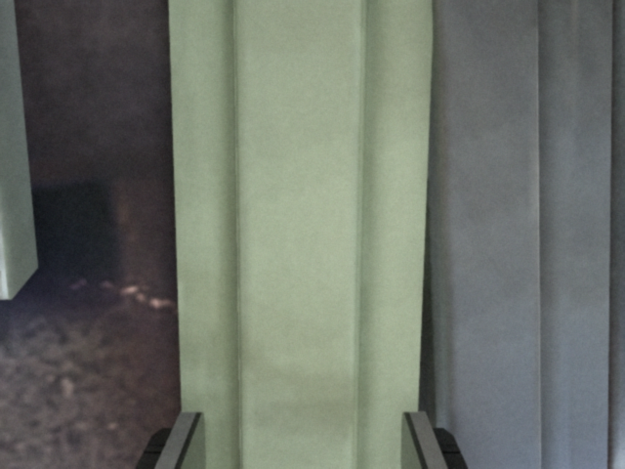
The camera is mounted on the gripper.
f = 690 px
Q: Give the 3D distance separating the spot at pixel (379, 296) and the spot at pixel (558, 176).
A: 73 millimetres
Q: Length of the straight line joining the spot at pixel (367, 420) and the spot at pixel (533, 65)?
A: 129 millimetres
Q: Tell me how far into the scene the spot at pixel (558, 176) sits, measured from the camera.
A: 234 millimetres
